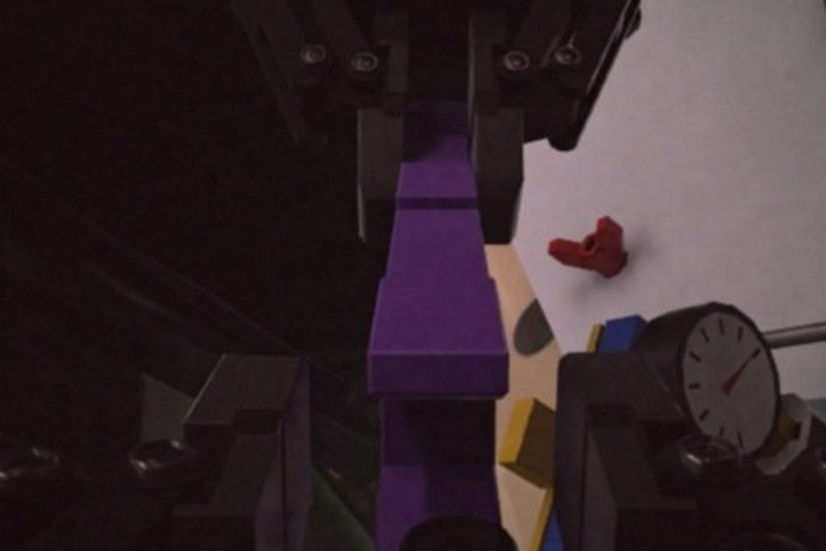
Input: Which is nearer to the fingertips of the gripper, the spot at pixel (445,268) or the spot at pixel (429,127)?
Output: My pick is the spot at pixel (445,268).
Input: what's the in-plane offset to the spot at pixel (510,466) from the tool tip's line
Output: Slide 2.7 centimetres to the right and 11.9 centimetres down.
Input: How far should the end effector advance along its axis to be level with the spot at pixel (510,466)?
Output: 24.3 centimetres from the fingertips.
